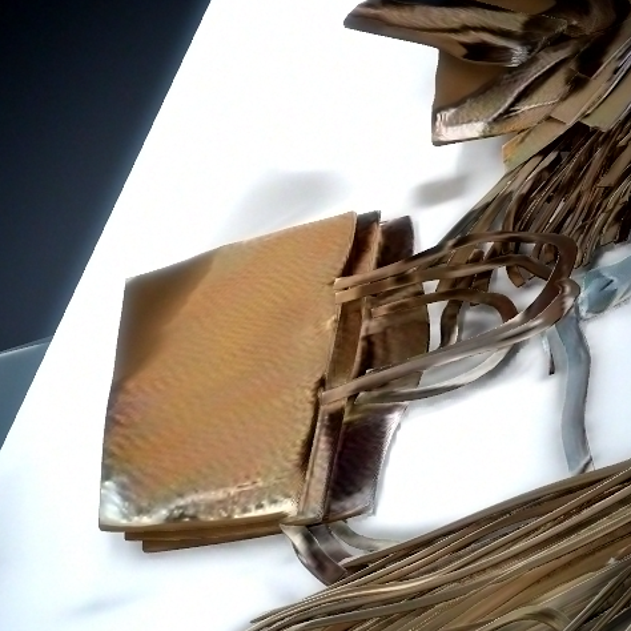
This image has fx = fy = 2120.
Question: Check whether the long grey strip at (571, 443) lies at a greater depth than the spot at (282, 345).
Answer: no

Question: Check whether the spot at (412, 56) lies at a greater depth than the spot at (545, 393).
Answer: yes

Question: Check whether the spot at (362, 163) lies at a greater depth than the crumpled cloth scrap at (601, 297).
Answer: yes

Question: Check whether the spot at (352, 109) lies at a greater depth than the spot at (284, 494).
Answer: yes

